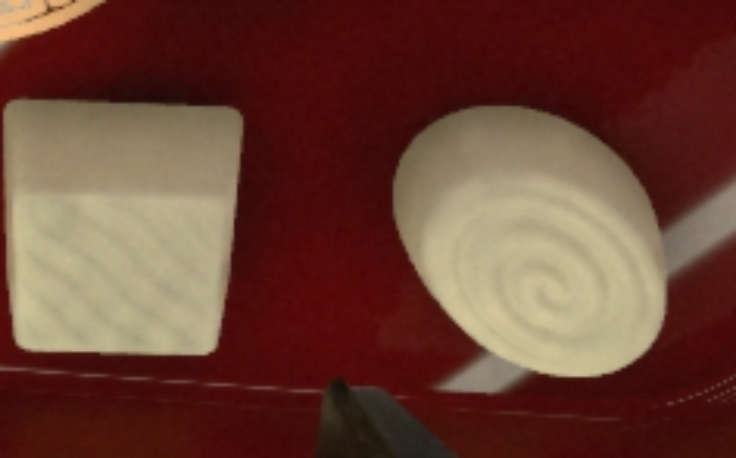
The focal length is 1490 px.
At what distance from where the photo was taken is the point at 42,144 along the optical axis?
159 mm

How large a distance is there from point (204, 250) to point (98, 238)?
0.012 m

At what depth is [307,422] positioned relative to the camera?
19.5 centimetres

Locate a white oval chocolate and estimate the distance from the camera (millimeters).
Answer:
(516,229), 168 millimeters

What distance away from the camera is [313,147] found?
17.3 centimetres

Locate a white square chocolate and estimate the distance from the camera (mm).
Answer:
(141, 213), 158 mm

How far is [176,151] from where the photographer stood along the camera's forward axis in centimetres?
16.2

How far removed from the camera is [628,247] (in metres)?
0.173

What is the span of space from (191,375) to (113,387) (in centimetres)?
1.0

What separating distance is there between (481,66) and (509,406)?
52 mm

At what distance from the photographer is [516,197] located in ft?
0.545

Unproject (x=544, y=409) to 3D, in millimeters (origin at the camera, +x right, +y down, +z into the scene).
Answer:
(23, 24, 201)

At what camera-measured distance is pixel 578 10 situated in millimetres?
167

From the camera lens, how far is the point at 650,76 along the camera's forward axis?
0.173 metres

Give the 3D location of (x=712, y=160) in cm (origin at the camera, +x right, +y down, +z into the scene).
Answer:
(4.0, -0.8, 18.1)

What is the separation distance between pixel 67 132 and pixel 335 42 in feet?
0.102
